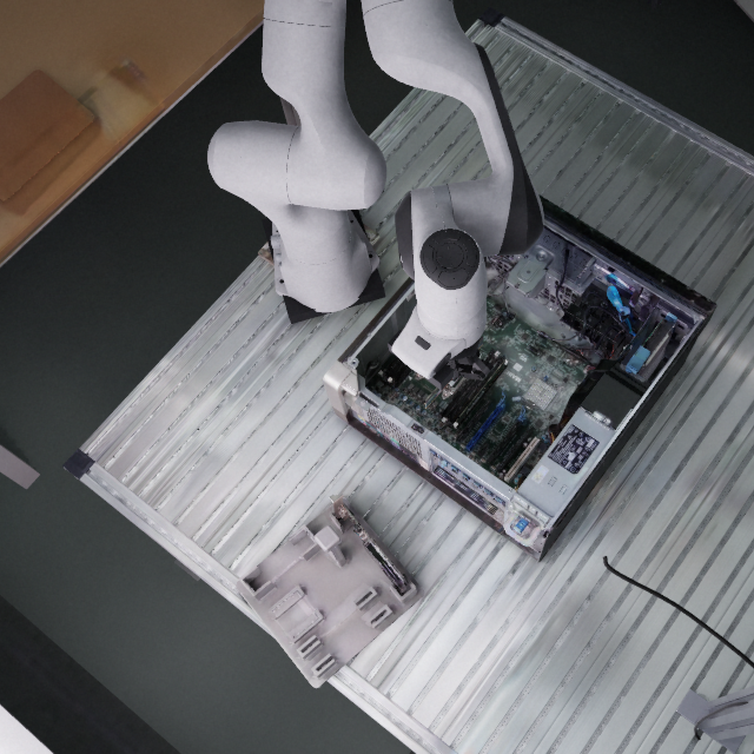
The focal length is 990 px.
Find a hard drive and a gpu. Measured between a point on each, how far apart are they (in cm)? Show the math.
Hard drive: at (653, 344), depth: about 151.8 cm
Gpu: at (398, 580), depth: about 147.3 cm
Offset in the image plane: about 52.4 cm
Depth offset = 151.8 - 147.3 = 4.5 cm
Total distance = sqrt(offset in the image plane^2 + depth offset^2) = sqrt(52.4^2 + 4.5^2) = 52.6 cm
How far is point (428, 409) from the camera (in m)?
1.637
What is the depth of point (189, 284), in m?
2.707
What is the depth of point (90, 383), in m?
2.600
